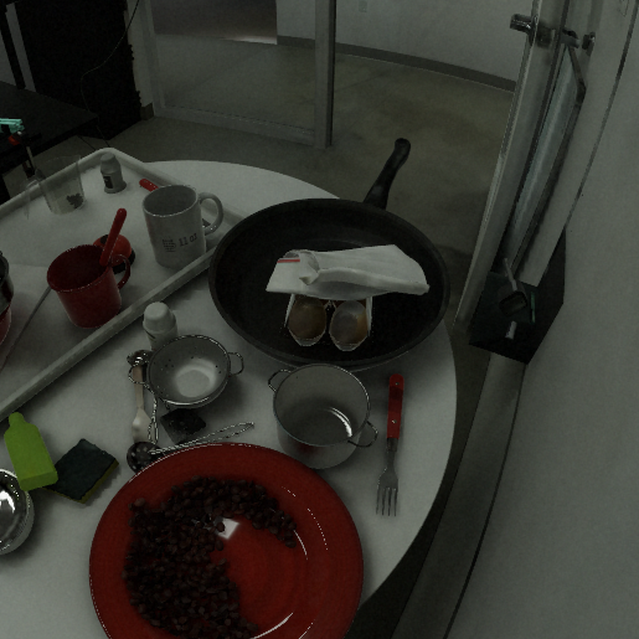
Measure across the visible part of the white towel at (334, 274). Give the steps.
Actual span ≈ 18.1 cm
Edges: (270, 278), (421, 270)
Span in pixels = √((421 − 270)² + (278 − 270)²) = 151 px
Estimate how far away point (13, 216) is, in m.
0.817
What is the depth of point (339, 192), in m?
2.098
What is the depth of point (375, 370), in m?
0.560
